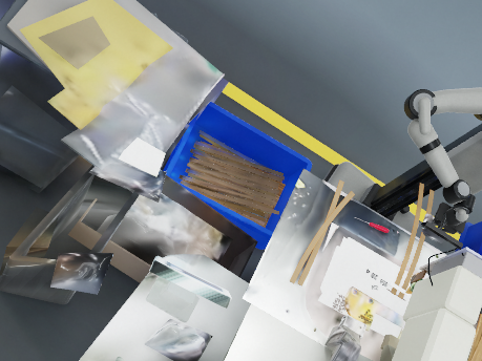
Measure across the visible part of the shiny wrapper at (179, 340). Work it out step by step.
Physical size: about 15.5 cm
Opposite edges: (158, 329), (202, 353)
Size in the image = sqrt((202 - 158)^2 + (353 - 329)^2) = 50 px
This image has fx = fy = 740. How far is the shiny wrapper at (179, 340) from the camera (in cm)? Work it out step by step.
Depth = focal length * physical size / size in the image = 740 * 15.5 / 50 = 229.4 cm
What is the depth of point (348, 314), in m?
2.363
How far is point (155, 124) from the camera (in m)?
2.610
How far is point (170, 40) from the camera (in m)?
2.718
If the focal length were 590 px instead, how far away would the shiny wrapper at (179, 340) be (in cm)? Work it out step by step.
Depth = focal length * physical size / size in the image = 590 * 15.5 / 50 = 182.9 cm
